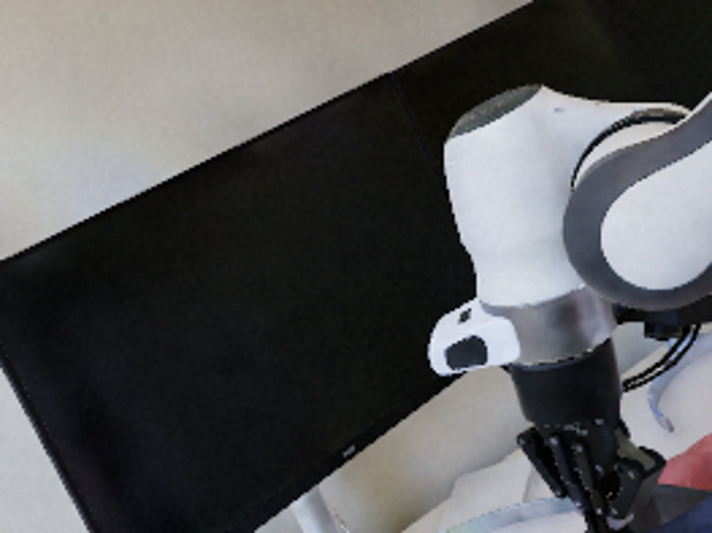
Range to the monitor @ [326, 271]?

1.29 m

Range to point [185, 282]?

1.18 m

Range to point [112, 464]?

1.09 m

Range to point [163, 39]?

1.42 m

